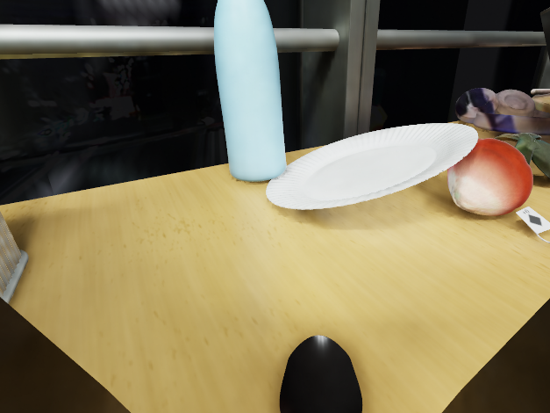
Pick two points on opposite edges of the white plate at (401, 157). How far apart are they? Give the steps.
Physical span ≈ 21.7 cm
Edge pixels: (265, 193), (477, 137)
Span in pixels = √((477 − 265)² + (193 − 137)²) = 219 px
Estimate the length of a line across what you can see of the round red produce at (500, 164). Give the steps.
Physical span ≈ 6.8 cm
Edge pixels: (485, 139), (523, 203)
Span in pixels = √((523 − 485)² + (203 − 139)²) = 74 px
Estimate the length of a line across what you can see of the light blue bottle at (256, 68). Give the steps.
Physical span ≈ 6.7 cm
Edge pixels: (216, 72), (278, 66)
Span in pixels = √((278 − 216)² + (72 − 66)²) = 62 px
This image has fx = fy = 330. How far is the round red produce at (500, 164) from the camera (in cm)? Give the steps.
Distance = focal length × physical span ÷ span in pixels = 330 × 6.8 ÷ 74 = 30.3 cm
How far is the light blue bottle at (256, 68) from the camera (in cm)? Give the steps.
Distance = focal length × physical span ÷ span in pixels = 330 × 6.7 ÷ 62 = 35.7 cm
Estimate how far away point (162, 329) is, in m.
0.197
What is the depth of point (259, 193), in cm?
36.8
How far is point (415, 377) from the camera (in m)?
0.169
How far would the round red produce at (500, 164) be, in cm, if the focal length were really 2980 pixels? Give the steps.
Distance = focal length × physical span ÷ span in pixels = 2980 × 6.8 ÷ 74 = 273.8 cm
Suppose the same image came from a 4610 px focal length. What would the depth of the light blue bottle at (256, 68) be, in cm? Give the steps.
Distance = focal length × physical span ÷ span in pixels = 4610 × 6.7 ÷ 62 = 498.2 cm
